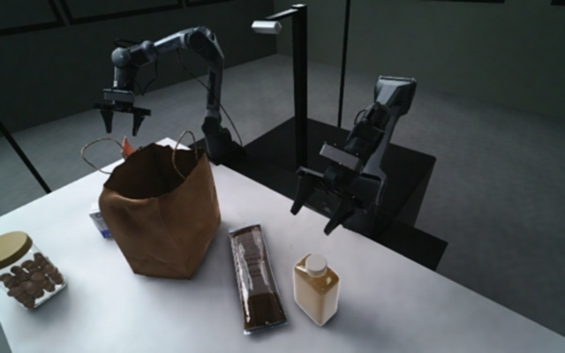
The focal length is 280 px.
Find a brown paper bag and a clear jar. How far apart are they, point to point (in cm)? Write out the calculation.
Brown paper bag: at (157, 223), depth ~ 57.3 cm
Clear jar: at (21, 274), depth ~ 60.8 cm
Gap across the image ~ 32.9 cm
Depth gap = 60.8 - 57.3 = 3.5 cm
Straight-line distance = sqrt(gap across the image**2 + depth gap**2) = sqrt(32.9**2 + 3.5**2) = 33.1 cm
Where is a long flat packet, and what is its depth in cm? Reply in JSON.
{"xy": [256, 311], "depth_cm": 59.5}
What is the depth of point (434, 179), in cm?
210.5
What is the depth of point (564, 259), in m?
1.521
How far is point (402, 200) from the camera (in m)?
0.958
